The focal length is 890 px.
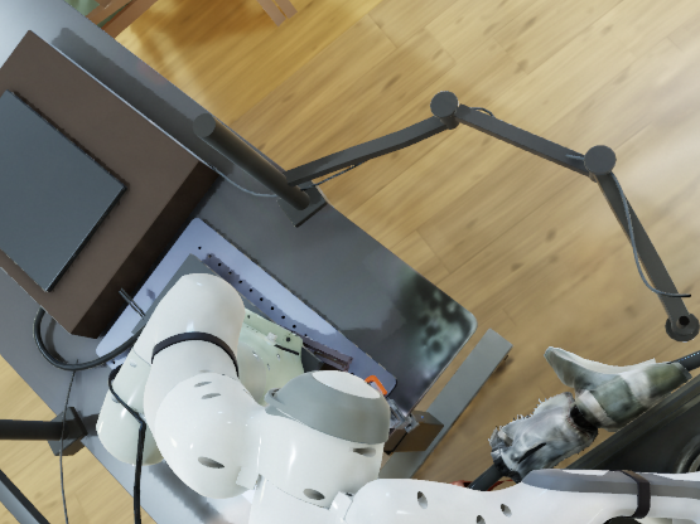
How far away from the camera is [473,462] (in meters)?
2.241

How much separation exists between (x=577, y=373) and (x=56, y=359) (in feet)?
2.939

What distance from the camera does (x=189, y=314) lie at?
41.57 inches

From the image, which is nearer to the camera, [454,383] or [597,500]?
[597,500]

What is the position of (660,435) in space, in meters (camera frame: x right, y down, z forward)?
(0.426, 0.238, 1.276)

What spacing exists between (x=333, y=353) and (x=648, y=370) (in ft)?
1.542

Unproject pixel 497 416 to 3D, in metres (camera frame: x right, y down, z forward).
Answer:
(0.361, 0.379, 2.246)

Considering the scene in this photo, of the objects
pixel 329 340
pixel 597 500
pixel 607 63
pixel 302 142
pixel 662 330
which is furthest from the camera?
pixel 302 142

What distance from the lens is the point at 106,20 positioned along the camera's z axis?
2.262 metres

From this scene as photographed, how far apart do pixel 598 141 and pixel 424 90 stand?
0.482m

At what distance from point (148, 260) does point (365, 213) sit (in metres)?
0.972

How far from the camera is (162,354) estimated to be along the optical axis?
1.008 meters

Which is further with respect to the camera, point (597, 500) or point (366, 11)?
point (366, 11)

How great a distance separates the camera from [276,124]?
256.3cm

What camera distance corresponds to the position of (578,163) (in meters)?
1.265

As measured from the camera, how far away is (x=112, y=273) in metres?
1.504

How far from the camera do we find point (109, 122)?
1.563 metres
